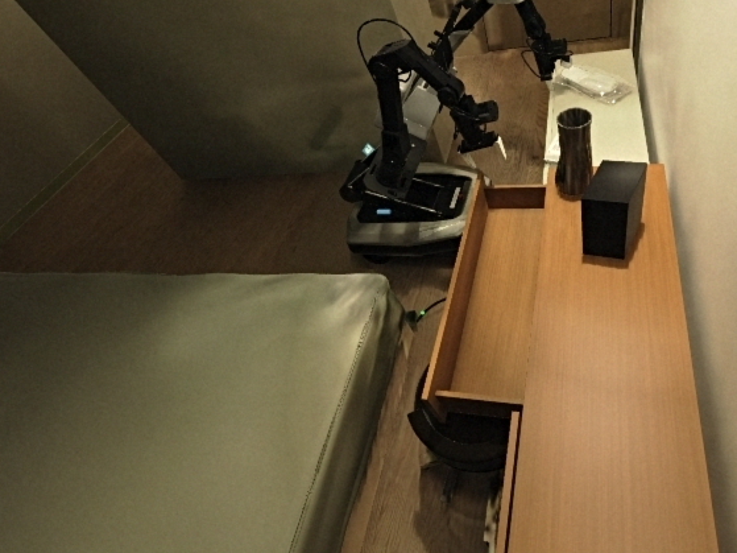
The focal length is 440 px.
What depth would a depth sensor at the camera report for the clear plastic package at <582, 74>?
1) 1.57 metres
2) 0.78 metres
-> 1
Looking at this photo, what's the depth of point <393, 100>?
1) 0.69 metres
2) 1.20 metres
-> 2
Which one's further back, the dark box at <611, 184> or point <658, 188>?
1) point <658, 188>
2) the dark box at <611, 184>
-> 1
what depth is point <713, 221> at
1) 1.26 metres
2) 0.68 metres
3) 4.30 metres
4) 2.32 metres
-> 2
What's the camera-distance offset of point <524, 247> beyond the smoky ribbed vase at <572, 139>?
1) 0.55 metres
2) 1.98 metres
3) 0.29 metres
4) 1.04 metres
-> 3
